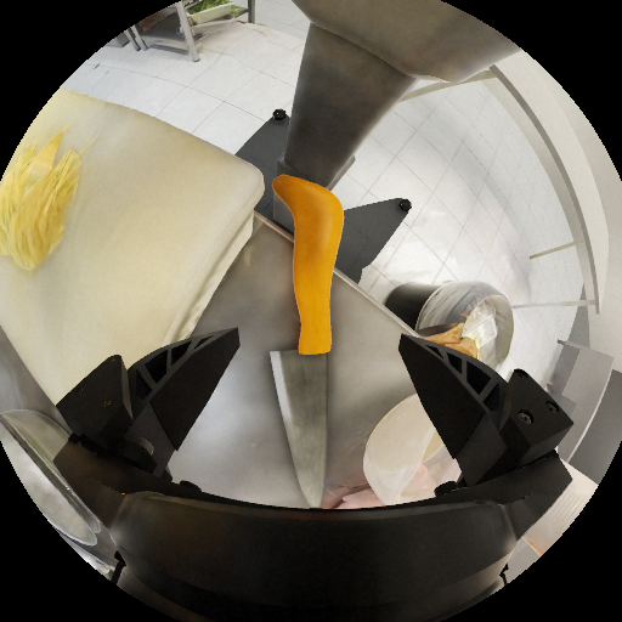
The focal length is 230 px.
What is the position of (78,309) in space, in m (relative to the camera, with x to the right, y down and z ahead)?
(-0.190, -0.001, 0.122)

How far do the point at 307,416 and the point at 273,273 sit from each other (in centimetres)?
12.9

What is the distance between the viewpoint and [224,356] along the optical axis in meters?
0.106

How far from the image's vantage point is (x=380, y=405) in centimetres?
22.1

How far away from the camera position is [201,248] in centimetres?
13.0

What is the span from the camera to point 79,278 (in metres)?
0.119

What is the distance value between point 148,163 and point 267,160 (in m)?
0.928

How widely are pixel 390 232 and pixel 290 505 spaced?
1.079m

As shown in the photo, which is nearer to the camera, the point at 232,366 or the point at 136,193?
the point at 136,193

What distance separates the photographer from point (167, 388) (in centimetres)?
6.3

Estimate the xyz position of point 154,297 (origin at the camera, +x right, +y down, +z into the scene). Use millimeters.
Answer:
(-104, -9, 130)

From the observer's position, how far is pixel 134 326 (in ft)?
0.429

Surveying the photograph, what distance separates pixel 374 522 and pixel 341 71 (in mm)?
246

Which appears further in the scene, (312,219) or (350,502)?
(350,502)

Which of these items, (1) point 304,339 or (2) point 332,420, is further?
(2) point 332,420

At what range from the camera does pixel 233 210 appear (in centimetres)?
13.0

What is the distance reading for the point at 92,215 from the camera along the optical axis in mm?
114
